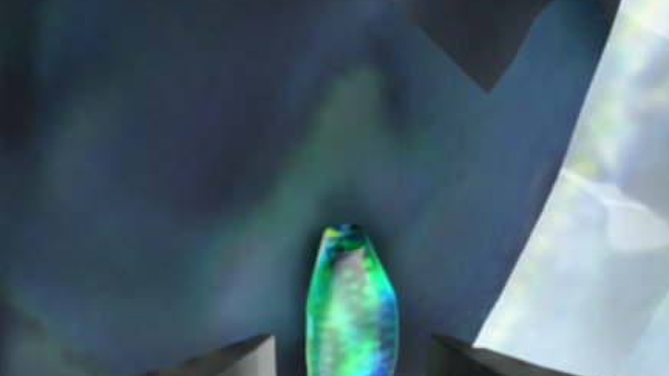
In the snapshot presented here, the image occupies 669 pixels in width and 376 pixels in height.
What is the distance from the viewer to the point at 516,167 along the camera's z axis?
8.8cm

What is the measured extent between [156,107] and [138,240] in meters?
0.028

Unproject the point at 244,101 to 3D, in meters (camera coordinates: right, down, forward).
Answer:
(-0.014, -0.014, 0.075)

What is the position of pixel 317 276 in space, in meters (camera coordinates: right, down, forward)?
(-0.003, 0.017, 0.088)

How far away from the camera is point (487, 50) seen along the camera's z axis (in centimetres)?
7.5

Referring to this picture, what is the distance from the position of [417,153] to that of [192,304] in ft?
0.185

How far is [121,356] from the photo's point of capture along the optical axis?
0.104 m

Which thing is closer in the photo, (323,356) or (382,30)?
(382,30)

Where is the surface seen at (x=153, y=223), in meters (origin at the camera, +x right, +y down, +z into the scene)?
(-0.033, 0.007, 0.086)

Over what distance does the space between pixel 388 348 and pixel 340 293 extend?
21 millimetres

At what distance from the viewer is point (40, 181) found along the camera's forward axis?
7.9 centimetres

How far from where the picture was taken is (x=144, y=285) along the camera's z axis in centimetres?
9.4

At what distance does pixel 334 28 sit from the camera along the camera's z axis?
0.230ft

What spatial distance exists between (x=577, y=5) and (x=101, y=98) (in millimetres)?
76

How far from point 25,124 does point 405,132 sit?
6.1cm

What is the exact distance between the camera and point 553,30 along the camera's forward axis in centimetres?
7.4

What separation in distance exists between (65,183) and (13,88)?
0.056 feet

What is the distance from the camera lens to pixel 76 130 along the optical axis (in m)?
0.075

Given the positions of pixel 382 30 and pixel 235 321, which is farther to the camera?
pixel 235 321

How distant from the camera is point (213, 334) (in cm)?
10.4
